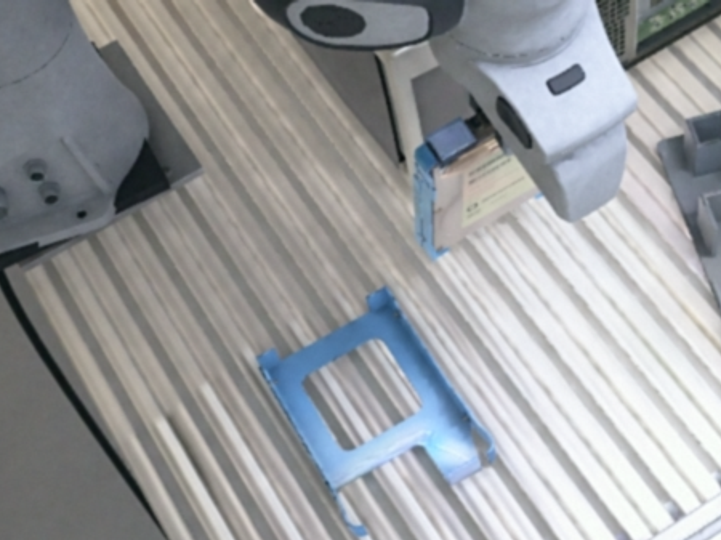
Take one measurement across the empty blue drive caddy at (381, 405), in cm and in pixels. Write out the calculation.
Actual size ≈ 11.2 cm
Edge pixels: (306, 449), (441, 371)
Apparent size = √((441 - 306)² + (449 - 371)²) = 156 px
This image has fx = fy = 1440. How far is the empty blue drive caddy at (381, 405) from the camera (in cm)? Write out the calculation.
Distance from the camera = focal length × actual size / apparent size = 1440 × 11.2 / 156 = 103.4 cm
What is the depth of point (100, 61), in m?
1.110
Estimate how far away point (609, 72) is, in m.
0.770
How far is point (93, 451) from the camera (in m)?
1.975
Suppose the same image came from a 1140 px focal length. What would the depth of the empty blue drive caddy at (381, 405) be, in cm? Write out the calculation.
Distance from the camera = focal length × actual size / apparent size = 1140 × 11.2 / 156 = 81.8 cm
